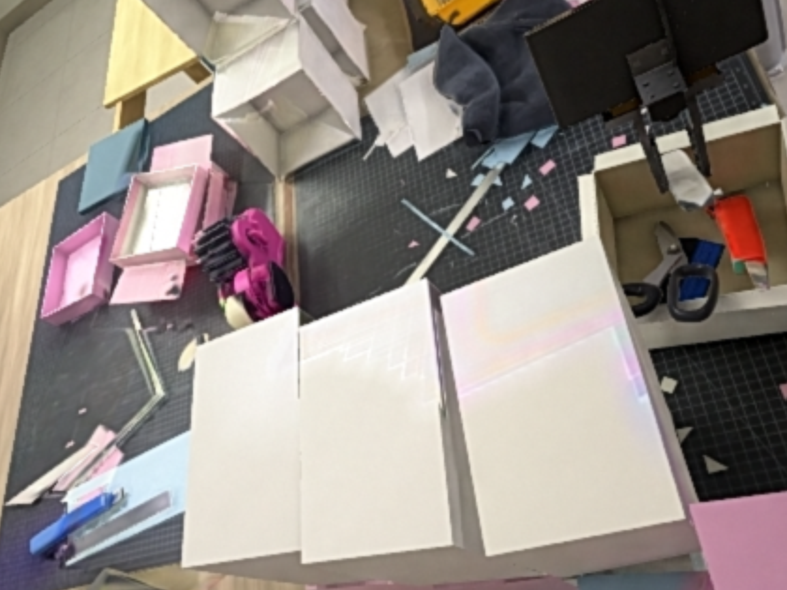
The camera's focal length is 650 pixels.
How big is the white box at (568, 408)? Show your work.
Actual size ≈ 19.7 cm
Edges: (539, 257), (600, 571)
Size in pixels = sqrt((600 - 539)^2 + (571 - 257)^2) = 320 px
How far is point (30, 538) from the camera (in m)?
1.054
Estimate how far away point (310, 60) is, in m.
0.890
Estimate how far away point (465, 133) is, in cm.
80.9
